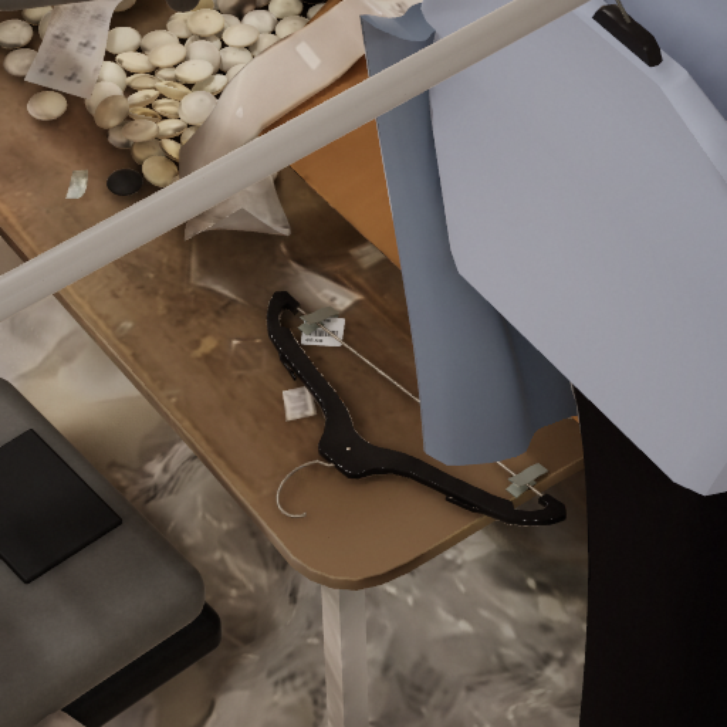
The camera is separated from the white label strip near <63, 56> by 314cm.
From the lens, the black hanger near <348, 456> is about 277cm away.
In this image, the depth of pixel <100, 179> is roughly 305cm.
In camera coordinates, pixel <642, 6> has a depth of 208cm.
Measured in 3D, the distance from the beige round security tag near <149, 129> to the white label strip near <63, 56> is 17cm.
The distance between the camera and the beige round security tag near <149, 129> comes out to 305cm.
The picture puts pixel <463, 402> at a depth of 244cm.
